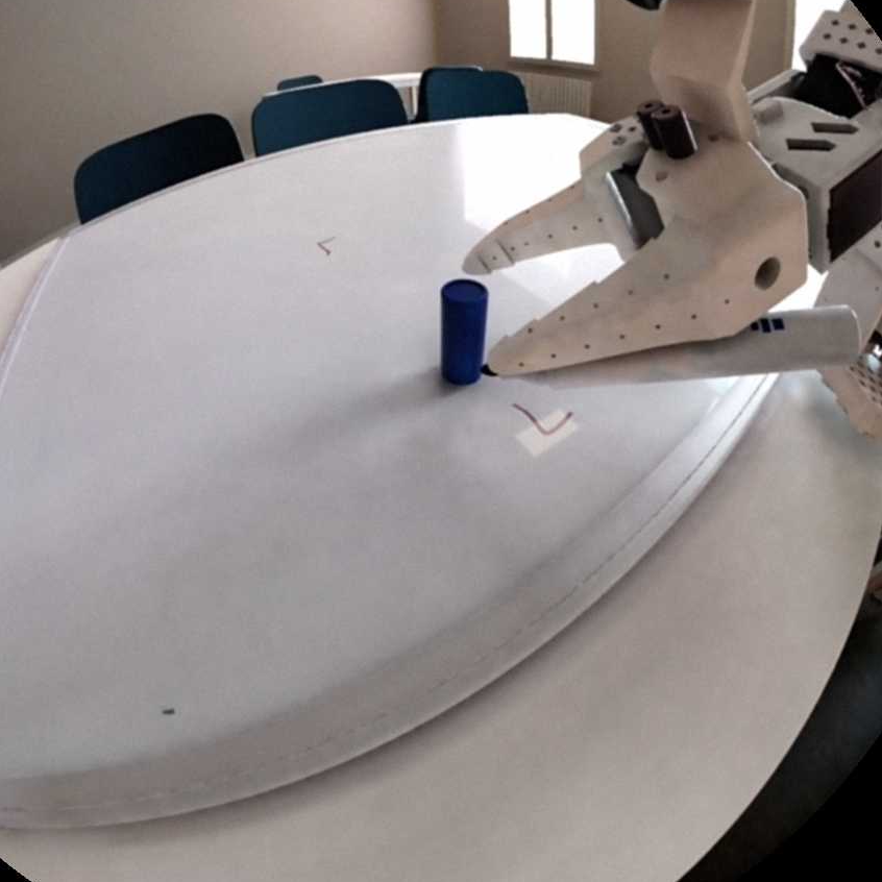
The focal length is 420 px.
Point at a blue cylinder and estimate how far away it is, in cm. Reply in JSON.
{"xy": [462, 309], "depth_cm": 13.3}
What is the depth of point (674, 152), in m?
0.075
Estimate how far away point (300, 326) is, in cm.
19.5
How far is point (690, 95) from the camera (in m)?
0.070
